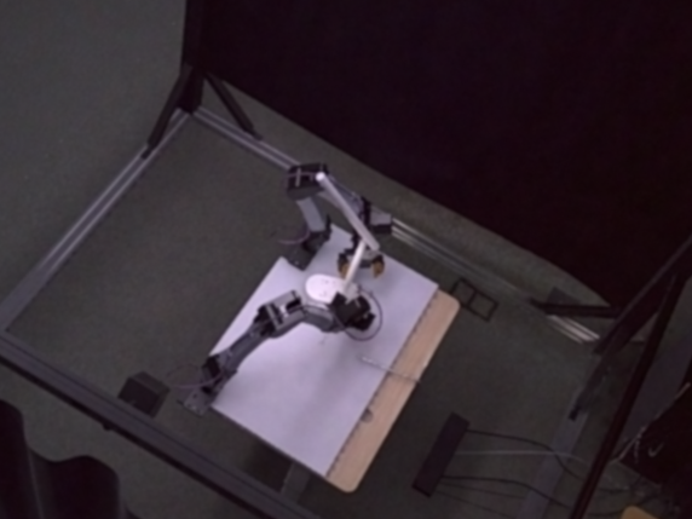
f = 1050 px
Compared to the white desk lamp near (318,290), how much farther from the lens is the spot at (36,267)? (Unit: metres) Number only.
0.56
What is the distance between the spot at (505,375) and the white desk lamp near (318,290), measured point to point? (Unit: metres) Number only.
1.09
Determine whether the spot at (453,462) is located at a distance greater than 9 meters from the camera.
No
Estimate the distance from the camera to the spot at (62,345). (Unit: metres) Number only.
3.86
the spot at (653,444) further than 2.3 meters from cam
Yes
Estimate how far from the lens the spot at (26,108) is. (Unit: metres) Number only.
4.37
